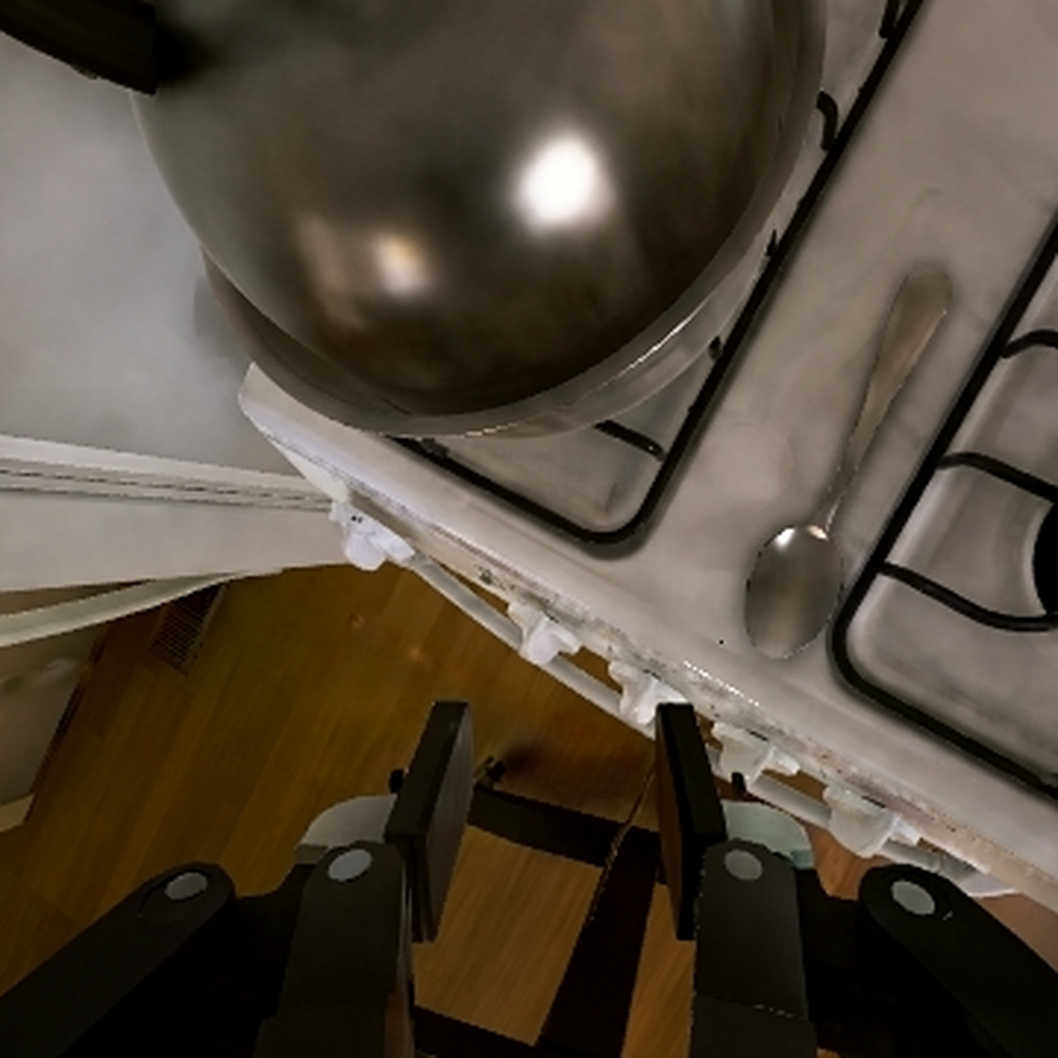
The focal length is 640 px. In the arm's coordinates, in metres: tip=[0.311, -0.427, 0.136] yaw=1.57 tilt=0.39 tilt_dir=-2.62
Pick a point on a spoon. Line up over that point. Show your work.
Spoon: at (774, 598)
Spot straight below the gripper: (657, 621)
Offset right in the picture ~ 0.056 m
Offset up in the picture ~ 0.013 m
Picture right, in the arm's axes = (cos(yaw), sin(yaw)) = (cos(1.57), sin(1.57)) = (0.001, 1.000)
Picture up, in the arm's axes = (-sin(yaw), cos(yaw)) = (-1.000, 0.001)
Move = offset right * picture right + offset up * picture up = 0.056 * (0.001, 1.000) + 0.013 * (-1.000, 0.001) = (-0.013, 0.056) m
Goal = tip + move = (0.311, -0.427) + (-0.013, 0.056) = (0.298, -0.371) m
Length of the move = sqrt((-0.013)**2 + 0.056**2) = 0.057 m
Lined up before moving (within 0.02 m)? 0.057 >= 0.02, so no
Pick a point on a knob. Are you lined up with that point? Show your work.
Knob: at (553, 642)
Spot straight below the gripper: (657, 621)
Offset right in the picture ~ -0.067 m
Offset up in the picture ~ -0.019 m
Picture right, in the arm's axes = (cos(yaw), sin(yaw)) = (cos(1.57), sin(1.57)) = (0.001, 1.000)
Picture up, in the arm's axes = (-sin(yaw), cos(yaw)) = (-1.000, 0.001)
Move = offset right * picture right + offset up * picture up = -0.067 * (0.001, 1.000) + (-0.019) * (-1.000, 0.001) = (0.019, -0.067) m
Goal = tip + move = (0.311, -0.427) + (0.019, -0.067) = (0.330, -0.494) m
Length of the move = sqrt(0.019**2 + (-0.067)**2) = 0.070 m
Lined up (within 0.02 m)? 0.070 >= 0.02, so no
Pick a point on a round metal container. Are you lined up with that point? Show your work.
Round metal container: at (292, 374)
Spot straight below the gripper: (657, 621)
Offset right in the picture ~ -0.105 m
Offset up in the picture ~ 0.095 m
Picture right, in the arm's axes = (cos(yaw), sin(yaw)) = (cos(1.57), sin(1.57)) = (0.001, 1.000)
Picture up, in the arm's axes = (-sin(yaw), cos(yaw)) = (-1.000, 0.001)
Move = offset right * picture right + offset up * picture up = -0.105 * (0.001, 1.000) + 0.095 * (-1.000, 0.001) = (-0.095, -0.105) m
Goal = tip + move = (0.311, -0.427) + (-0.095, -0.105) = (0.216, -0.532) m
Length of the move = sqrt((-0.095)**2 + (-0.105)**2) = 0.142 m
Lined up (within 0.02 m)? 0.142 >= 0.02, so no
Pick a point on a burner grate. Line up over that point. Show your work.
Burner grate: at (718, 351)
Spot straight below the gripper: (657, 621)
Offset right in the picture ~ 0.032 m
Offset up in the picture ~ 0.132 m
Picture right, in the arm's axes = (cos(yaw), sin(yaw)) = (cos(1.57), sin(1.57)) = (0.001, 1.000)
Picture up, in the arm's axes = (-sin(yaw), cos(yaw)) = (-1.000, 0.001)
Move = offset right * picture right + offset up * picture up = 0.032 * (0.001, 1.000) + 0.132 * (-1.000, 0.001) = (-0.132, 0.032) m
Goal = tip + move = (0.311, -0.427) + (-0.132, 0.032) = (0.179, -0.395) m
Length of the move = sqrt((-0.132)**2 + 0.032**2) = 0.136 m
Lined up before moving (within 0.02 m)? 0.136 >= 0.02, so no
